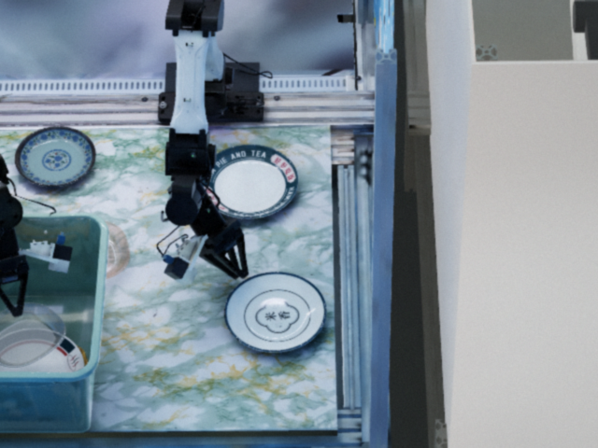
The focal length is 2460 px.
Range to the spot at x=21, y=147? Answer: About 4.60 m
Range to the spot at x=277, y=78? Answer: About 4.73 m
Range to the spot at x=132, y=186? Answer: About 4.55 m
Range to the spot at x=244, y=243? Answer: About 4.34 m
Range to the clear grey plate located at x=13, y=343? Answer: About 4.16 m
